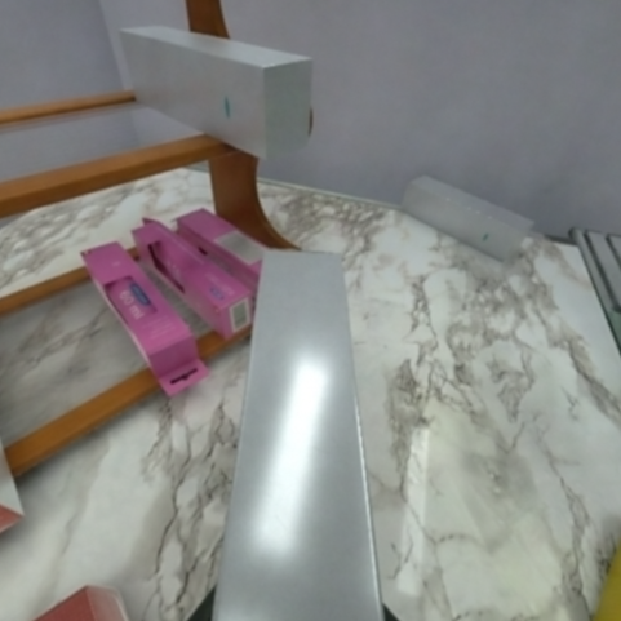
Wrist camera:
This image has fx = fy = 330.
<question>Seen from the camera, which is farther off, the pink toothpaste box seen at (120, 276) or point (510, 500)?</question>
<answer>The pink toothpaste box seen at (120, 276).</answer>
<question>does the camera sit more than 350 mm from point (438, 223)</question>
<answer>Yes.</answer>
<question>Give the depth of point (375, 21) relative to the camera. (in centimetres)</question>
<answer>47.6 cm.</answer>
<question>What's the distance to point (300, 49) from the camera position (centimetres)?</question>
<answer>51.1 cm.</answer>
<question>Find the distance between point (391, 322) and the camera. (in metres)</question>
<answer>0.359 m.</answer>
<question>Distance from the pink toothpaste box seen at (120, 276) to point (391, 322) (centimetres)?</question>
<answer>26.9 cm.</answer>
